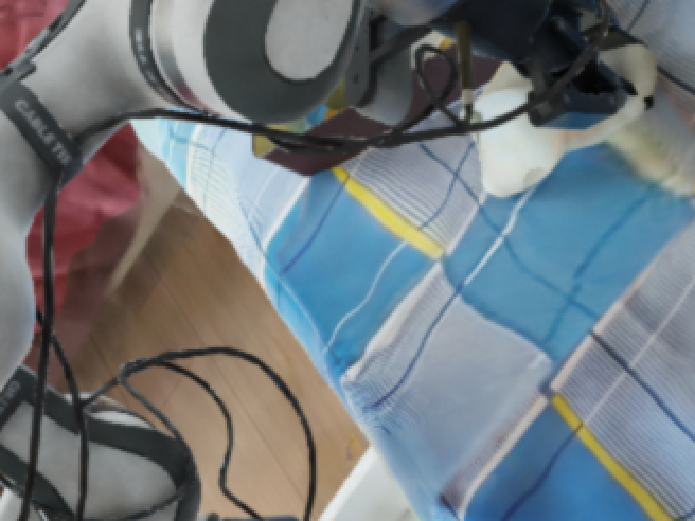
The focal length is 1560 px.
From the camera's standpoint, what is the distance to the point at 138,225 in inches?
78.53

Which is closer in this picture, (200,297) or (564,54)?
(564,54)

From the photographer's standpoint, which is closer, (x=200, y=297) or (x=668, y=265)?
(x=668, y=265)

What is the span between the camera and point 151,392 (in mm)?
2114

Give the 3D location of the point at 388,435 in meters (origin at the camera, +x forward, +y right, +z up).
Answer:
(1.116, 0.030, -0.125)

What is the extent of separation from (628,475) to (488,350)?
16.3cm

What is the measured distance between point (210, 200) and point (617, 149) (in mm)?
485

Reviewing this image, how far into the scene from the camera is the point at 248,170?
4.434ft

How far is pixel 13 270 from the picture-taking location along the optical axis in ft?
2.467

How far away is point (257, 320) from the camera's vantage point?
1983 millimetres

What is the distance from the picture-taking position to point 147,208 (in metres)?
1.987

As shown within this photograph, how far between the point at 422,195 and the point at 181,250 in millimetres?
1048

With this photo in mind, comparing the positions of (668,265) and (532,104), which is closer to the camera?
(532,104)

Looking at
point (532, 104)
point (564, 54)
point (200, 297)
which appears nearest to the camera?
point (532, 104)

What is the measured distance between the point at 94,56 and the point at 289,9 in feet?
0.461

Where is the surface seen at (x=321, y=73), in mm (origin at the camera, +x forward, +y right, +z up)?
(803, -13, 96)

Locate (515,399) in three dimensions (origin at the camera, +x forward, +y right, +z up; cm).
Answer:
(102.4, 11.1, -9.2)

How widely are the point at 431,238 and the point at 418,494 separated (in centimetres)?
18.9

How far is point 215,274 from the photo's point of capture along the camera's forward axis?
6.854ft

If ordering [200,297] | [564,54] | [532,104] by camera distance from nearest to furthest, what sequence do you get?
[532,104]
[564,54]
[200,297]

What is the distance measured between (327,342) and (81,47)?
0.395 m

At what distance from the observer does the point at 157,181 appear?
197.2 centimetres

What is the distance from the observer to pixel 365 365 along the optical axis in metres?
1.150
